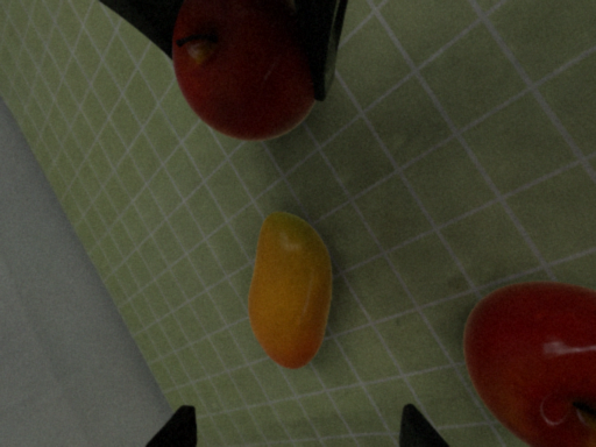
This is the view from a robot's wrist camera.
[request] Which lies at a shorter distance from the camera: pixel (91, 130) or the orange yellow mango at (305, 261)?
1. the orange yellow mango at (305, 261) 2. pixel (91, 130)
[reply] 1
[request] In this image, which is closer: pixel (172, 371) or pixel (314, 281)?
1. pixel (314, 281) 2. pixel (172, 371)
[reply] 1
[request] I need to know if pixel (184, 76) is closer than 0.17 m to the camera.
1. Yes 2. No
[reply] 1
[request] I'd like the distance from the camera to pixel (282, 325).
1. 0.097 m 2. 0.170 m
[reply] 2
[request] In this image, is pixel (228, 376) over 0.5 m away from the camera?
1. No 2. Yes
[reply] 1
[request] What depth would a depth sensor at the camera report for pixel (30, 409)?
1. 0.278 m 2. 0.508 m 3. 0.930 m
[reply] 1
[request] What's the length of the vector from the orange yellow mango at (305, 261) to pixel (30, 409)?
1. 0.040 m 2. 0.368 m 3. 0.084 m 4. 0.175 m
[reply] 2
